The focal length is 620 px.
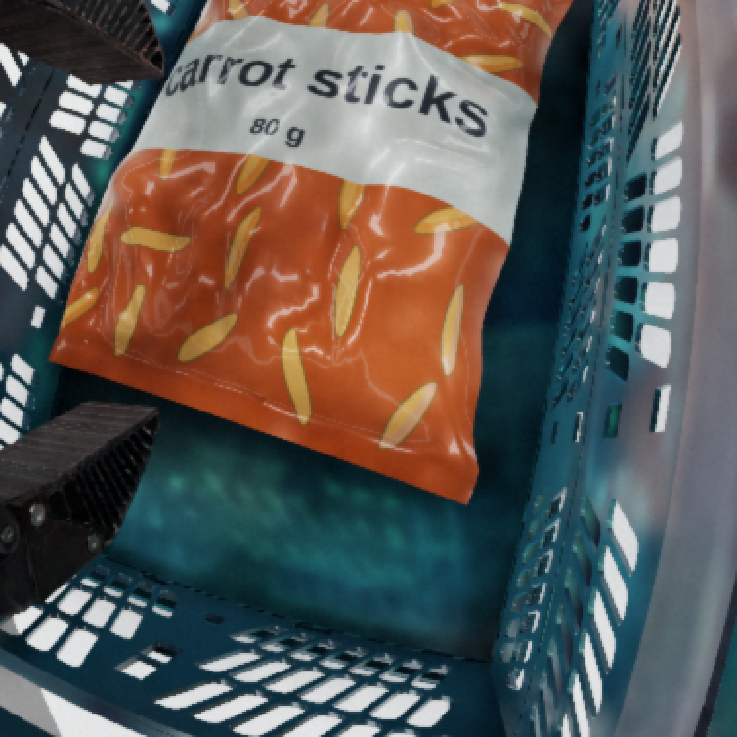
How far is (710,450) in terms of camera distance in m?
0.07

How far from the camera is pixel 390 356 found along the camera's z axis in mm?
170

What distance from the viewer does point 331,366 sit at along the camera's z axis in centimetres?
17.3

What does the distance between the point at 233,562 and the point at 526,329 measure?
13.1 centimetres

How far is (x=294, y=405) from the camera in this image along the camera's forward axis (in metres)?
0.19

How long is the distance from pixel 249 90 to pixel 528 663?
185 mm

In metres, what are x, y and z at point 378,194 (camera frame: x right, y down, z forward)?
(0.003, -0.049, 0.171)

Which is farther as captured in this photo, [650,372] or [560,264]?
[560,264]

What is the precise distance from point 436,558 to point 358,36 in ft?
0.57

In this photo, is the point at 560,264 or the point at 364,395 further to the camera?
the point at 560,264

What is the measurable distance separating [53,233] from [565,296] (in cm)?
21.4

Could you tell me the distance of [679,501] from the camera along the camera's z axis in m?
0.07

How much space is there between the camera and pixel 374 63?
17.6 centimetres

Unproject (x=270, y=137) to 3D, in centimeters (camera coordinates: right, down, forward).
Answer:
(-3.0, -6.9, 17.6)

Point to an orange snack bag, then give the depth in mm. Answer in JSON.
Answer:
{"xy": [360, 290], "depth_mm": 166}

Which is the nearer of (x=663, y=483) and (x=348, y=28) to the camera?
(x=663, y=483)

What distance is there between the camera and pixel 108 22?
0.12 meters

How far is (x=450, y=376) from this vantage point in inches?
6.86
